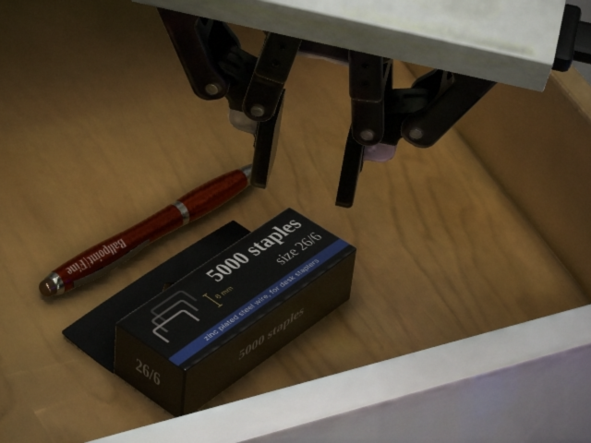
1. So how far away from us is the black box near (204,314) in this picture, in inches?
34.7 inches
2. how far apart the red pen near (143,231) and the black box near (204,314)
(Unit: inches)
3.2 inches
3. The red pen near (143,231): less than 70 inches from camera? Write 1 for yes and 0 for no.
1
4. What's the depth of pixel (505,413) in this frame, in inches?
30.9 inches
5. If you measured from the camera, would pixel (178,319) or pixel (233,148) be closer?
pixel (178,319)
